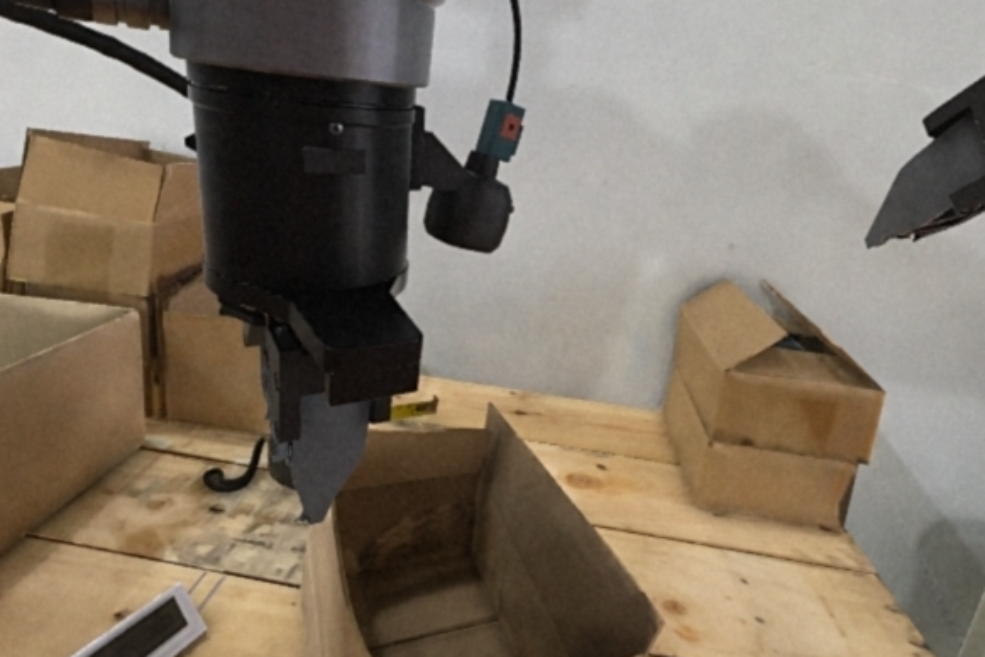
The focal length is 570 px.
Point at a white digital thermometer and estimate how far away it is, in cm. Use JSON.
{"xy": [156, 642], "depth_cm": 31.0}
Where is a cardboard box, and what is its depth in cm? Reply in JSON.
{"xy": [748, 407], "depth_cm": 46.6}
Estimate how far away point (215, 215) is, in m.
0.168
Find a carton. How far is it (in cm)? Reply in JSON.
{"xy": [789, 495], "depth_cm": 48.0}
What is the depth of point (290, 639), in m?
0.334
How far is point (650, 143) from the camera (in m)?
0.591
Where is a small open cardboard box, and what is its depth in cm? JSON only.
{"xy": [420, 564], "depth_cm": 39.4}
